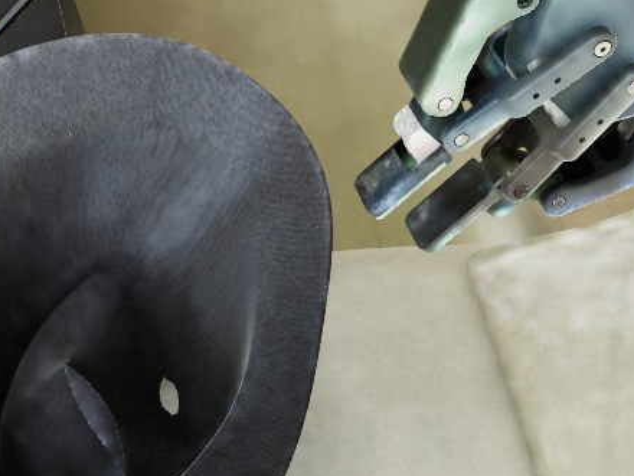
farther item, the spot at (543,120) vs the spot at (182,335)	The spot at (182,335)
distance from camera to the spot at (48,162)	22.0 in
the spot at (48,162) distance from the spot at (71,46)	2.3 in
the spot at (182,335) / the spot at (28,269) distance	3.5 in
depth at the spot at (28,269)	23.2 in
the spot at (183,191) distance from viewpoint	23.2 in
